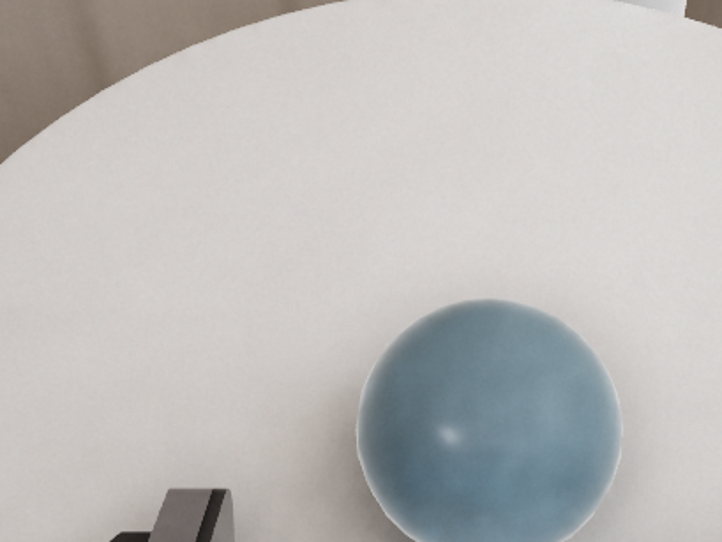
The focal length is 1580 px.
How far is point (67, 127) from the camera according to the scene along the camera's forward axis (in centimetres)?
24.6

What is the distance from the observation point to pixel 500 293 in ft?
0.741

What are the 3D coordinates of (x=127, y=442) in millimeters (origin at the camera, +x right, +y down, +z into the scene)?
(-31, 23, 216)

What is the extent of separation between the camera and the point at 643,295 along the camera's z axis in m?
0.224

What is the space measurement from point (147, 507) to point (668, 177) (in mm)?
90

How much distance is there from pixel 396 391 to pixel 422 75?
8.0 centimetres

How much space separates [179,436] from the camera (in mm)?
216

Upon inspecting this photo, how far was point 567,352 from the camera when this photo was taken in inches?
7.19

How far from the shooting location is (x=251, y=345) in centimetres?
22.3

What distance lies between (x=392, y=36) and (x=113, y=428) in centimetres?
7.9

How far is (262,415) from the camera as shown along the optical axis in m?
0.217

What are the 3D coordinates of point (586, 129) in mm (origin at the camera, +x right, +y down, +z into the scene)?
(35, -22, 241)

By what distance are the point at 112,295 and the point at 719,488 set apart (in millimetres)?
89

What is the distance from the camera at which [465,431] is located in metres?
0.177

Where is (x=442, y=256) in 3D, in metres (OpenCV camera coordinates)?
(0.012, -0.002, 0.230)

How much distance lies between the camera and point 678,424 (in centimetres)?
21.3
